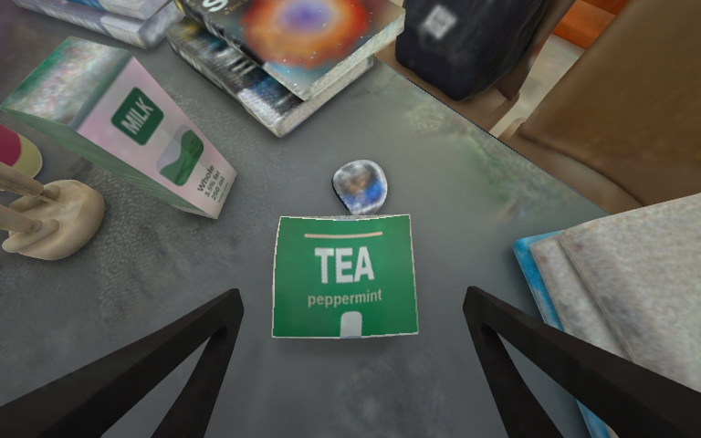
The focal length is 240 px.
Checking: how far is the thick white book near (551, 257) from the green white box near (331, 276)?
Roughly 0.161 meters in a straight line.

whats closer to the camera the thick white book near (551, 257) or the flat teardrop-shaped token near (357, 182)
The thick white book is in front.

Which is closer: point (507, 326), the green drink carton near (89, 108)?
Should be point (507, 326).

